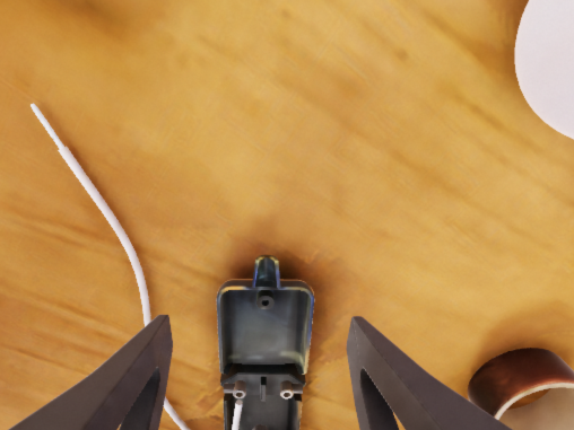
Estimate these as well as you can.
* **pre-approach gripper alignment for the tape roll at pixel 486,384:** 95 mm to the right and 49 mm down.
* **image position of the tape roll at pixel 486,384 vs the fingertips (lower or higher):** Lower.
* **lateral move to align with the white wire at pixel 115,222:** 48 mm to the left.
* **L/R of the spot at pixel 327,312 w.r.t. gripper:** Right.
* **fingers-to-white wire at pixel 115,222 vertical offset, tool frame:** 25 mm up.
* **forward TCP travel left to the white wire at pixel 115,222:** 25 mm.
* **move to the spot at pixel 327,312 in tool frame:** 26 mm to the right, 16 mm down and 25 mm forward.
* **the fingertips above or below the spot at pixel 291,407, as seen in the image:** Above.
